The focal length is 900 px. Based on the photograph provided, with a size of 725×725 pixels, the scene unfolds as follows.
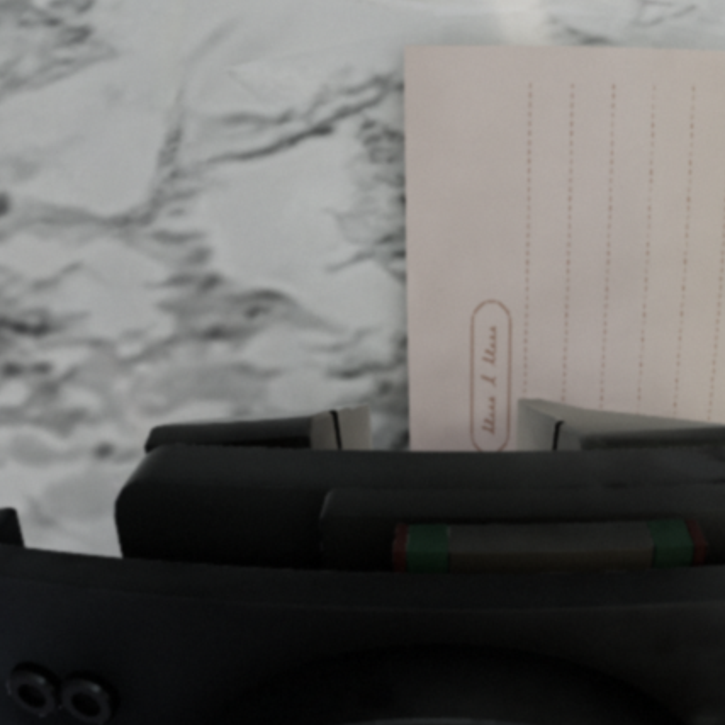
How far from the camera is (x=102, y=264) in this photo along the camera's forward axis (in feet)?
0.639

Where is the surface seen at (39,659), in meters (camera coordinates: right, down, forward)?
(-0.032, 0.030, 0.083)

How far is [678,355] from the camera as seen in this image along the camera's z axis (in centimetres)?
18.5

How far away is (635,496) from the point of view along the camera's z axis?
8.7 centimetres

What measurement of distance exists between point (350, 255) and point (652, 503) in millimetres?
113

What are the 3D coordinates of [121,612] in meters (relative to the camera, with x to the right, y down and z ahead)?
(-0.022, 0.023, 0.079)

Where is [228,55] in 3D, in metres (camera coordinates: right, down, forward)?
(-0.028, -0.062, 0.175)

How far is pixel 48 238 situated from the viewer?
194 mm

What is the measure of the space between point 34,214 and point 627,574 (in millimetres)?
159

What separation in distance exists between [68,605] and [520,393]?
0.422 feet

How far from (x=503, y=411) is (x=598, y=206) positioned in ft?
0.161

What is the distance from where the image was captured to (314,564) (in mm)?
96

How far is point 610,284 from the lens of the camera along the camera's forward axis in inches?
7.12

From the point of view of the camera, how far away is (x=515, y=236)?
0.179 meters

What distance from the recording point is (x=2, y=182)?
0.191 meters

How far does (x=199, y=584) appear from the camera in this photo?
79 mm
